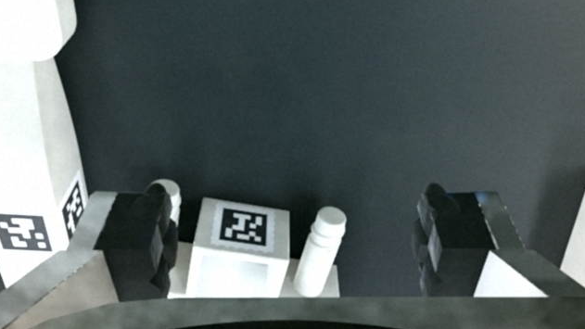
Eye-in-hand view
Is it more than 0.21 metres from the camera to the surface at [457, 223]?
Nope.
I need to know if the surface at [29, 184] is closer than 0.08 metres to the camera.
Nope.
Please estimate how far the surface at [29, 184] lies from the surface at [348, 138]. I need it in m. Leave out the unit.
0.123
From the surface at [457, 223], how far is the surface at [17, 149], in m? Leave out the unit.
0.156
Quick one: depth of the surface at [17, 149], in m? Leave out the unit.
0.185
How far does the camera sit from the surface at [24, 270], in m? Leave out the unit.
0.220
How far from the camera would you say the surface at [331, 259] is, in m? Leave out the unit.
0.230
